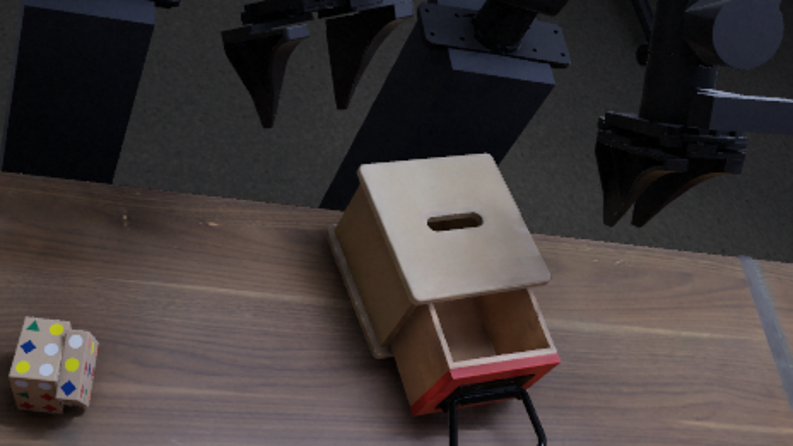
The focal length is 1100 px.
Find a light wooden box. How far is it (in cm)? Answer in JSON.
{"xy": [417, 245], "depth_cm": 99.9}
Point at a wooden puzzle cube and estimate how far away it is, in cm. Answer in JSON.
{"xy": [50, 361], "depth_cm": 88.0}
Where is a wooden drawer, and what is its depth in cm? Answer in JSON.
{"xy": [498, 359], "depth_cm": 97.3}
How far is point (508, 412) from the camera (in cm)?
106.0
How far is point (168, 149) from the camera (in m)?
2.240
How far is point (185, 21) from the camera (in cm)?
246.6
